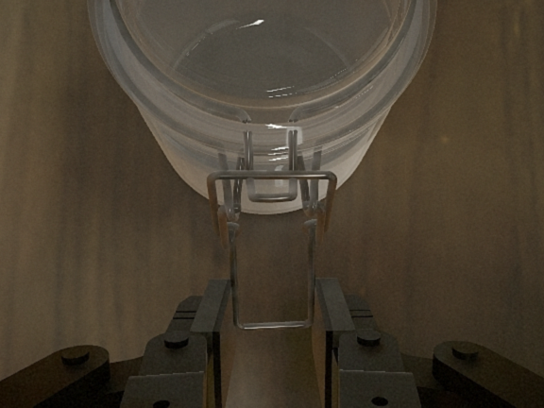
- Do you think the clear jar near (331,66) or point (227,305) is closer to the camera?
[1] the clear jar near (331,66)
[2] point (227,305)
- 1
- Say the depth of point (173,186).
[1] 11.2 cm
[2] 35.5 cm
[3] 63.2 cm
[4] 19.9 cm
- 4
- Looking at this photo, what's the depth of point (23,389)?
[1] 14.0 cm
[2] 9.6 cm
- 2
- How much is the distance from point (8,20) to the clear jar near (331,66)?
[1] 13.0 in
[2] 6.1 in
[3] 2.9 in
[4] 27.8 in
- 2
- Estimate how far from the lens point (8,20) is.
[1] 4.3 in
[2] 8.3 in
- 2
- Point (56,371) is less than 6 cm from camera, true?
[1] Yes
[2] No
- 2
